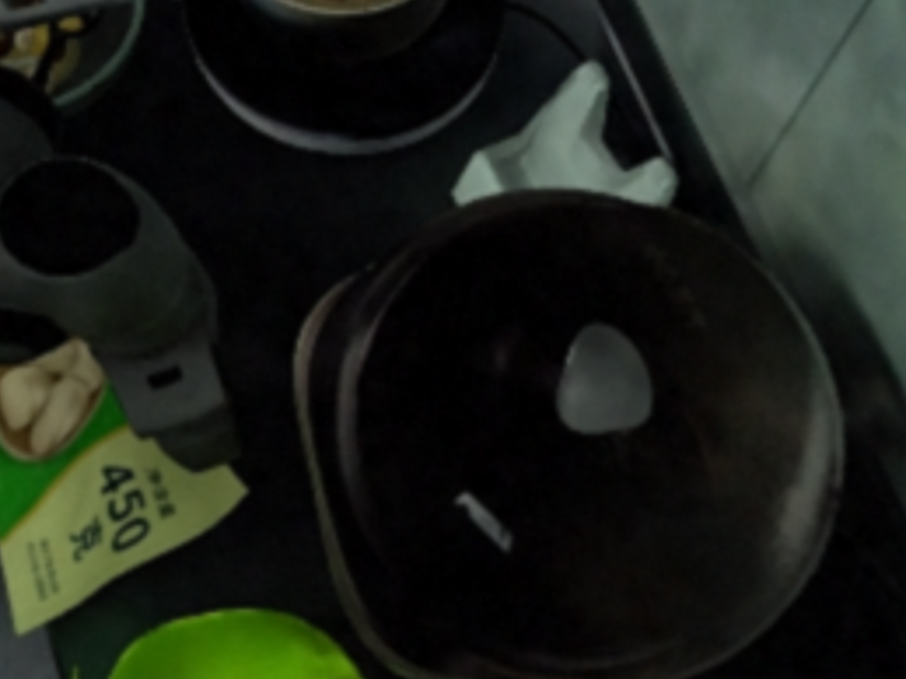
Query: Please compute the straight-line distance between the saucepan at (x=306, y=22) and the dark lid at (x=669, y=449). Reply in plain English.
Result: Somewhere around 454 mm.
Query: Can you estimate how wide the dark lid at (x=669, y=449) actually is? Reply in plain English.
Result: Maybe 281 mm.
Query: Which is the more distant of the dark lid at (x=669, y=449) and the saucepan at (x=306, y=22)? Reply in plain English.
Result: The farther one is the saucepan.
